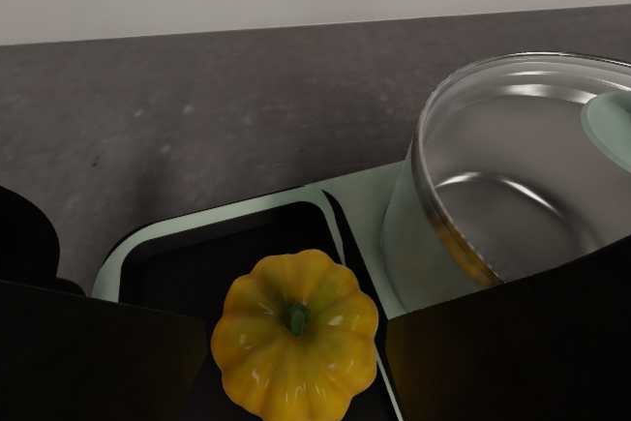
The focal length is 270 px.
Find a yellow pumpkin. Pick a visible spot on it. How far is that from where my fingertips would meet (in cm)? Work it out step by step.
Where the fingertips would meet: at (296, 335), depth: about 8.1 cm
Yellow pumpkin: at (294, 325), depth: about 10.0 cm
Ahead = object depth - fingertip depth = 10.0 - 8.1 = 1.9 cm
Right of the fingertips: about -0.2 cm
Down from the fingertips: about 0.6 cm
Total distance = sqrt(ahead^2 + right^2 + down^2) = sqrt(1.9^2 + (-0.2)^2 + 0.6^2) = 2.0 cm
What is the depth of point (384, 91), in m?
0.36
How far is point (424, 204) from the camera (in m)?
0.11
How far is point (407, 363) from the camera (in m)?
0.06
